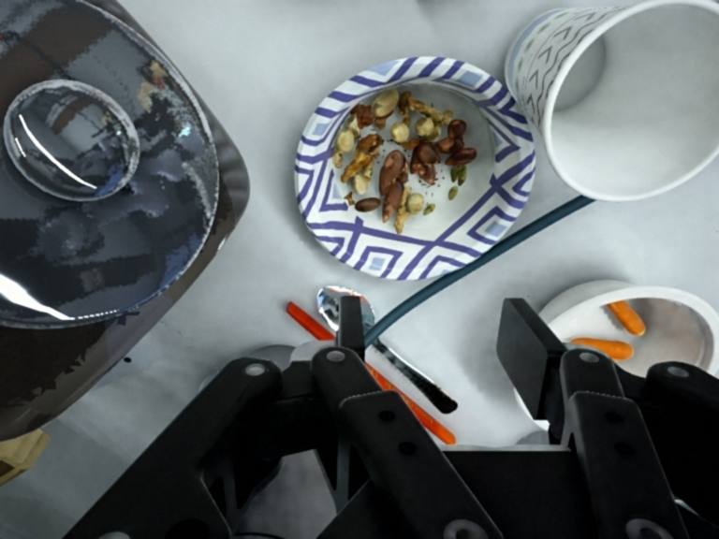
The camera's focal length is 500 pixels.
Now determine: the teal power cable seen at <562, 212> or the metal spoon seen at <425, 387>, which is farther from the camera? metal spoon
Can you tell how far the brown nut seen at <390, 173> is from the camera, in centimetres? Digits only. 33.7
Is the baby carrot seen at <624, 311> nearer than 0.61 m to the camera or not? yes
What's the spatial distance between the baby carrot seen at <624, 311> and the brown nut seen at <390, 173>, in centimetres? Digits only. 22.7
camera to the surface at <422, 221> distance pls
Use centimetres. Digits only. 37.2
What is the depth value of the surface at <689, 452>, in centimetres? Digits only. 12.2
